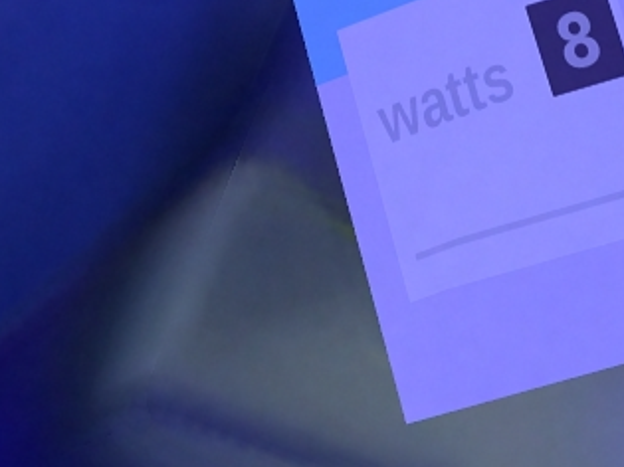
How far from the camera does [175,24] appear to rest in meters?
0.301

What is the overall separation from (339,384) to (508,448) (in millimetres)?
56

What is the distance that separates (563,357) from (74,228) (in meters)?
0.123

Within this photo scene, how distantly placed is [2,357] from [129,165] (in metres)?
0.060

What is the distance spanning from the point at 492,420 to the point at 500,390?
0.349 ft

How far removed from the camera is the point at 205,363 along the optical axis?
1.232ft

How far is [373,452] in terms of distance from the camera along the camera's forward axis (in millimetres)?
368

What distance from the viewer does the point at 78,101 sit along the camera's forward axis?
0.270 metres

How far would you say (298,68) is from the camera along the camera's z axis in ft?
1.240

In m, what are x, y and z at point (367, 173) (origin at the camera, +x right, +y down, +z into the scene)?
(0.013, -0.014, 0.268)

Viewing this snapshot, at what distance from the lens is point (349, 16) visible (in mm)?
271

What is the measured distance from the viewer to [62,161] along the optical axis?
0.273 metres

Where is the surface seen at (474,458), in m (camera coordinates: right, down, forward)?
(0.051, 0.070, 0.365)

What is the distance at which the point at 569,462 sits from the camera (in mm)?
362

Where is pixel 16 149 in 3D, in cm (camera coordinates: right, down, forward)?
(-6.4, -1.8, 25.3)

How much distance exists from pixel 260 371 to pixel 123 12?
141 mm

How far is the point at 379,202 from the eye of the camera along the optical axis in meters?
0.268

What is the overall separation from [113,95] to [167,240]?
7.4cm
